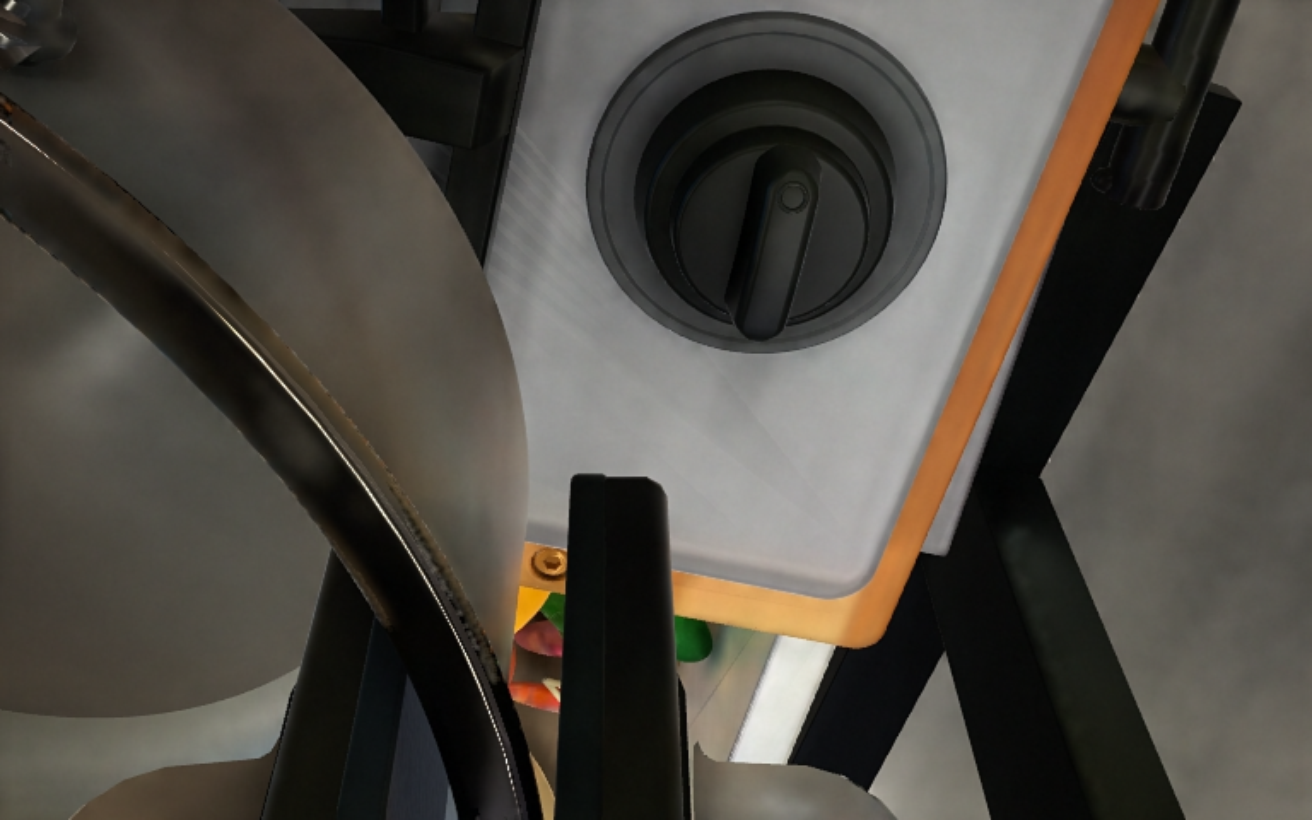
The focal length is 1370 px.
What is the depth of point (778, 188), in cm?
16.7
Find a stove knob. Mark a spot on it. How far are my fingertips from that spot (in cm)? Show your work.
Where the fingertips would meet: pixel (525, 593), depth ≈ 10.8 cm
Stove knob: pixel (755, 163), depth ≈ 17.2 cm
Ahead = object depth - fingertip depth = 17.2 - 10.8 = 6.4 cm
Right of the fingertips ≈ 2.3 cm
Down from the fingertips ≈ -4.5 cm
Total distance = √(ahead² + right² + down²) = √(6.4² + 2.3² + (-4.5)²) = 8.2 cm
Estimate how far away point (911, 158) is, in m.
0.185
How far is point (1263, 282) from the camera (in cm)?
84.9
